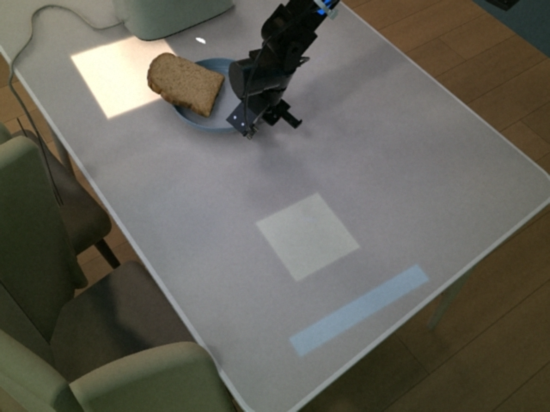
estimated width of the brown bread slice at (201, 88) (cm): 15
